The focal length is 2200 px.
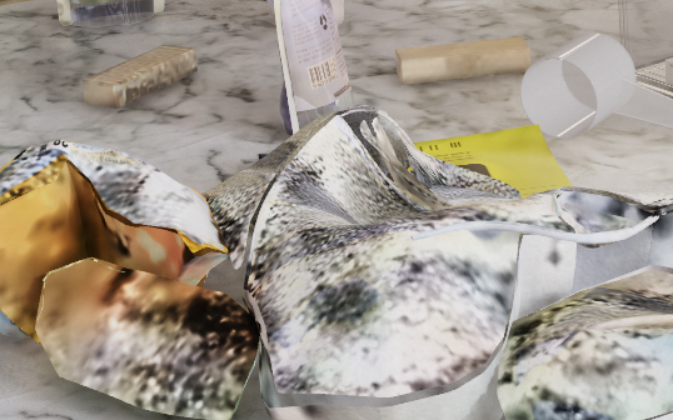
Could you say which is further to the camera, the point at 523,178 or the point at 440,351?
the point at 523,178

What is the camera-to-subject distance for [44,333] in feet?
3.030

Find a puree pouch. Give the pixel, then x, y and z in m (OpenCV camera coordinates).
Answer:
(299,45), at (-0.020, -0.089, 1.184)

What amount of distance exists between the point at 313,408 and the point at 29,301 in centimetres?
17.5

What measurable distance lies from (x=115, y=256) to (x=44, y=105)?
0.366m

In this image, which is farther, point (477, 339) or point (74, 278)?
point (74, 278)

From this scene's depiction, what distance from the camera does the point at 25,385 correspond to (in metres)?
0.931

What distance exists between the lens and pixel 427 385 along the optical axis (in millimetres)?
820

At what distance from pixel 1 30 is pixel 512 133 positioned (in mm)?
432

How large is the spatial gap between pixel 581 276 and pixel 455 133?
265 mm

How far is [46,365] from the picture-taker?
3.112ft

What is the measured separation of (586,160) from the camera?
1137 mm

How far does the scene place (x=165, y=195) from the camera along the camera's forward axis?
3.074 ft

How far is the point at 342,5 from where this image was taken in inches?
54.84

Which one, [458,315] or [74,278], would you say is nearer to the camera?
[458,315]

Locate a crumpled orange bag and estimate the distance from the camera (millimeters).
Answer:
(43, 248), 943 millimeters

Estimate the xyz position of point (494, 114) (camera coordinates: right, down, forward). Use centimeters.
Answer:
(8.8, -5.3, 121.7)

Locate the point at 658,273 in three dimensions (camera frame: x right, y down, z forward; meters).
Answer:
(0.133, 0.026, 0.906)

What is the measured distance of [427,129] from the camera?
47.33 inches

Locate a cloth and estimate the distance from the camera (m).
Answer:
(621,285), 0.891 m
